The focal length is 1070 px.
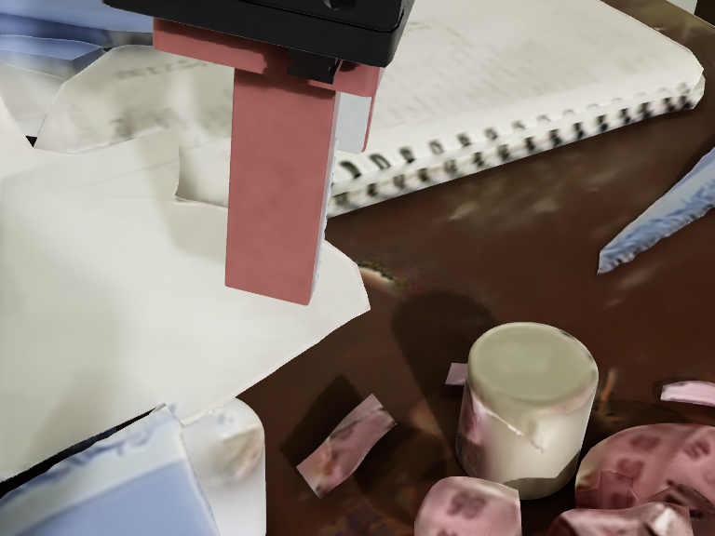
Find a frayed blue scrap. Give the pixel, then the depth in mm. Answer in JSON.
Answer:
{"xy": [679, 210], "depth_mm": 429}

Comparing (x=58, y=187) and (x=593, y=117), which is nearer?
(x=58, y=187)

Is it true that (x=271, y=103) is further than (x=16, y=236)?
No

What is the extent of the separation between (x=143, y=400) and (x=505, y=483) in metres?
0.11

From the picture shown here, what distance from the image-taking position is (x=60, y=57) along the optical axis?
1.529ft

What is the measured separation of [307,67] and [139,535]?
0.13 m

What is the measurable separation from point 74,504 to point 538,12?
0.36 m

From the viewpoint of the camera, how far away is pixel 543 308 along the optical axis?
38.1cm

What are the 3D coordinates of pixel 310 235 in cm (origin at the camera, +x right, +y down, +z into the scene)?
(-1.0, -0.7, 22.1)

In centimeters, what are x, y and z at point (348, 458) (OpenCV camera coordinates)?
(-0.2, 5.4, 30.4)

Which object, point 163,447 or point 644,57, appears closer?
point 163,447

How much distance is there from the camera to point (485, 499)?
0.27 metres

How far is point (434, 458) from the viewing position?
32.5 cm

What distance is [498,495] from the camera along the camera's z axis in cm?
27.5

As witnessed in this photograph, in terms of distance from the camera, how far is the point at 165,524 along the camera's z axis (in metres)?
0.24

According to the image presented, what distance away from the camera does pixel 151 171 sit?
35.9cm

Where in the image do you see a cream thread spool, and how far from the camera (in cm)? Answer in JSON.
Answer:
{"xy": [508, 432], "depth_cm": 29.6}

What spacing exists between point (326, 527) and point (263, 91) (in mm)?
149

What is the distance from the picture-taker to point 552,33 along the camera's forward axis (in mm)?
509
